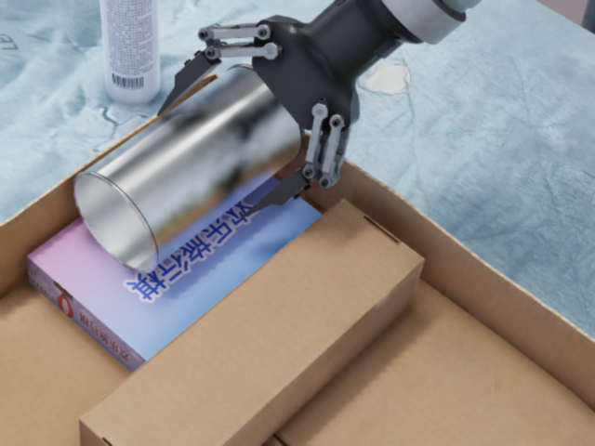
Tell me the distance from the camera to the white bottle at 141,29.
97.9 centimeters
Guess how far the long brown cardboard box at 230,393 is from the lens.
82.7 centimeters
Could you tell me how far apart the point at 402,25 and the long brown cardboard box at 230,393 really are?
26.0 centimeters
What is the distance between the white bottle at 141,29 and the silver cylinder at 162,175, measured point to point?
16.7 centimeters
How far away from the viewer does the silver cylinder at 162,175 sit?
86.3 centimeters
